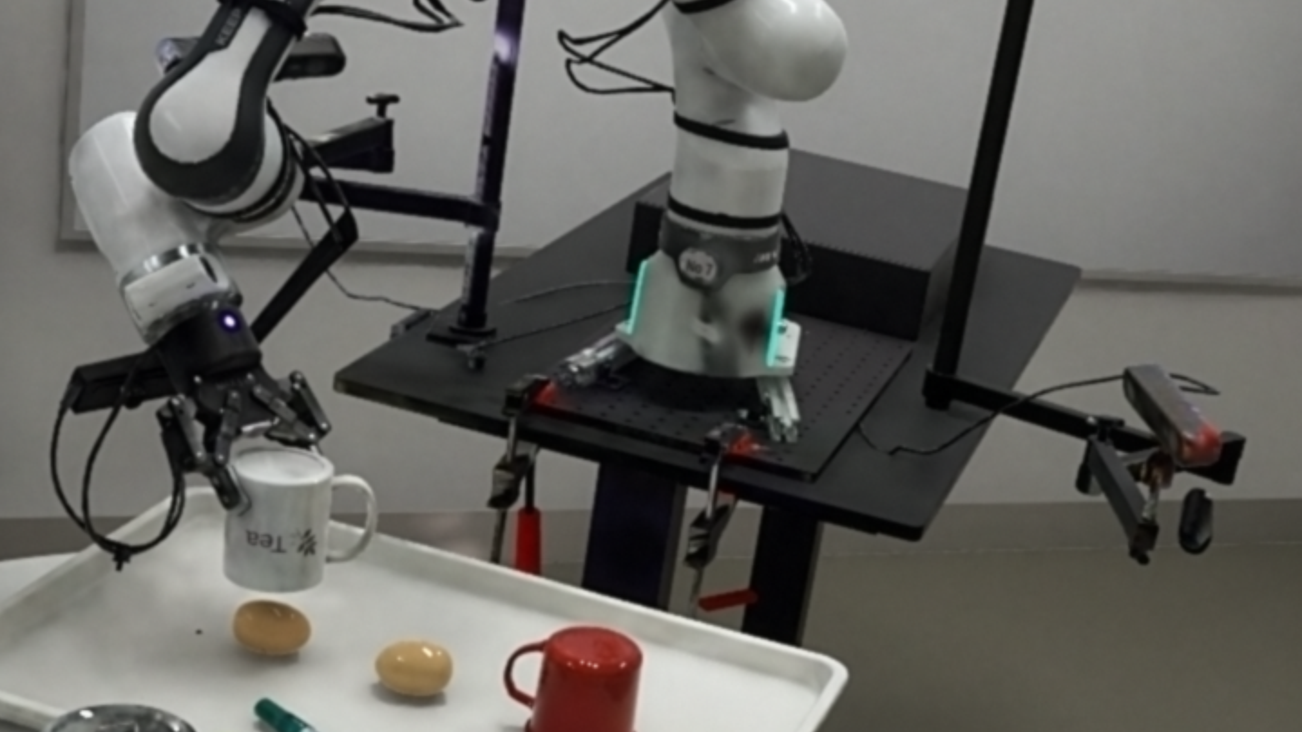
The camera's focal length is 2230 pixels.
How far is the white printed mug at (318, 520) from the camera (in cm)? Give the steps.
Actual span: about 12.1 cm
Edges: (224, 516), (376, 524)
Span in the image = sqrt((376 - 224)^2 + (524 - 516)^2) = 152 px
Distance = focal length * actual span / span in the image = 2230 * 12.1 / 152 = 177.5 cm
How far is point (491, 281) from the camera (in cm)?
251.8
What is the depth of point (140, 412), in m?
3.47
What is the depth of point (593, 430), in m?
2.14
